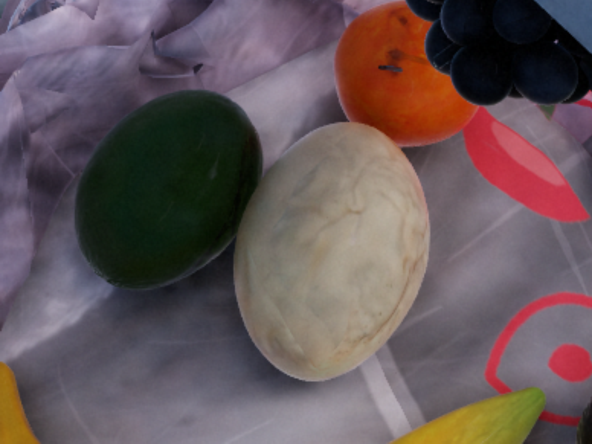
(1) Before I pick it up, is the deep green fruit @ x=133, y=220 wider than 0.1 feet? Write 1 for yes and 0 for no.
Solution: 1
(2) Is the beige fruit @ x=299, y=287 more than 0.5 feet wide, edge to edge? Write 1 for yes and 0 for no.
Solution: 0
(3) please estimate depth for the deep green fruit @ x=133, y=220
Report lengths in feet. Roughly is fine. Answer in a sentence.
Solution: By my estimate, the deep green fruit @ x=133, y=220 is 4 feet from the camera.
